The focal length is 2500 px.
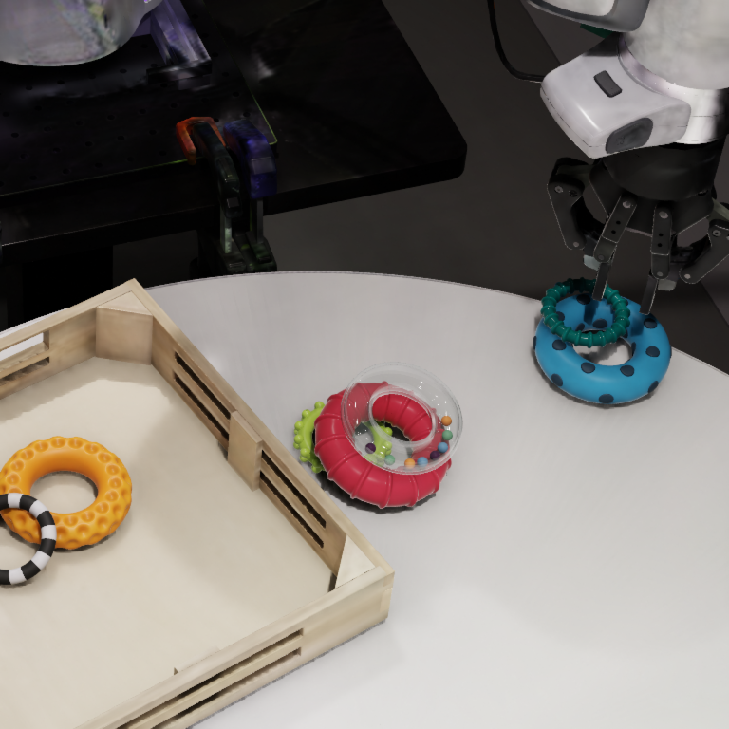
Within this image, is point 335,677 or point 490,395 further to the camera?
point 490,395

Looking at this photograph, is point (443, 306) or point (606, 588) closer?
point (606, 588)

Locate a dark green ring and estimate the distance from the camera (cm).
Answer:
(581,340), 174.2 cm

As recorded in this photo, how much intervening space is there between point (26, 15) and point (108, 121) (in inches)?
4.15

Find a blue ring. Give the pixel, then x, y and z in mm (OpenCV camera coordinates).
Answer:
(636,370), at (189, 4, 1739)

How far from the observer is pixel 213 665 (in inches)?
59.31

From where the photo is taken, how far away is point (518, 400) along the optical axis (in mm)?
1748

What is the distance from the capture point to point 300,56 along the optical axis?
2014 millimetres

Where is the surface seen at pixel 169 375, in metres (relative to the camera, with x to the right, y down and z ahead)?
(-0.134, 0.007, 1.715)

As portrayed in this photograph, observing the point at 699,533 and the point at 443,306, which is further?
the point at 443,306

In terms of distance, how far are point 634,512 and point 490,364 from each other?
0.16 m

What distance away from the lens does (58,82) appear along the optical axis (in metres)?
1.95

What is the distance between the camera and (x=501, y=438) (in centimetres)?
172.3

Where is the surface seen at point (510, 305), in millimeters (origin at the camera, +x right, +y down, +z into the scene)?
(106, -43, 1810)

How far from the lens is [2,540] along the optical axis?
5.316 ft

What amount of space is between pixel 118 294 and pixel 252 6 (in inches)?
17.07

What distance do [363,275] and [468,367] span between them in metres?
0.11

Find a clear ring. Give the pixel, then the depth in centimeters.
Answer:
(372, 439), 163.7 centimeters

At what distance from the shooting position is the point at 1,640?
5.142 ft

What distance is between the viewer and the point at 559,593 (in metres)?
1.64

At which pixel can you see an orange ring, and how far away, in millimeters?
(103, 477), 1637 millimeters
